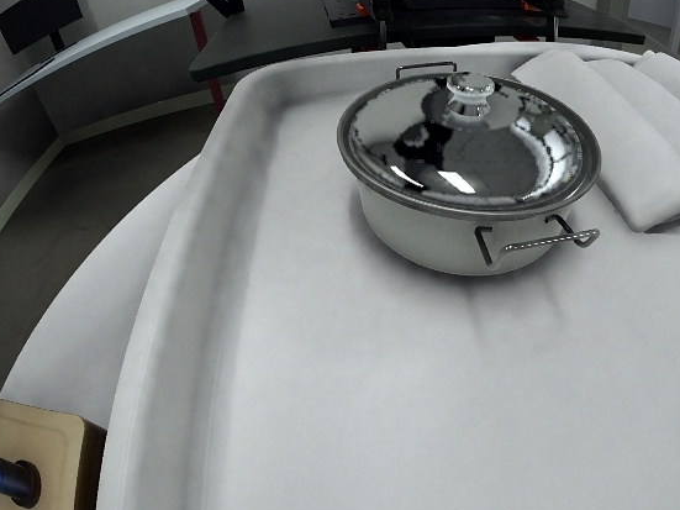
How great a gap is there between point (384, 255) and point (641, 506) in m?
0.125

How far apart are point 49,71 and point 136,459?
70.81 inches

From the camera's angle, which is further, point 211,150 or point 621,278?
point 211,150

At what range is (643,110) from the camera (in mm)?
156

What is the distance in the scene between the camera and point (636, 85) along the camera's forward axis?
0.163 m

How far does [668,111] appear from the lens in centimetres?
14.5

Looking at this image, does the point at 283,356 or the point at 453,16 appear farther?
the point at 453,16

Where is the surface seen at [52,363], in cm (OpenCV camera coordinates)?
(-13.5, 5.2, 12.8)

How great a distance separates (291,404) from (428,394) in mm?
41

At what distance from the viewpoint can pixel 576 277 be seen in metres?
0.114

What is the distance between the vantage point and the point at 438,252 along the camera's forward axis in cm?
11.5

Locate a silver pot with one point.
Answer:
(422, 229)

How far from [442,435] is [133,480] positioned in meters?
0.083

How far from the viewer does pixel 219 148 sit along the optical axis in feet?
0.512

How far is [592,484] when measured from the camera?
7.0cm

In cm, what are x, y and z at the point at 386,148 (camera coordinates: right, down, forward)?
(1.4, -3.3, 10.9)

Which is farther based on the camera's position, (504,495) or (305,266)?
(305,266)

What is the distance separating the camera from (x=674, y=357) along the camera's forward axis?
3.31 inches
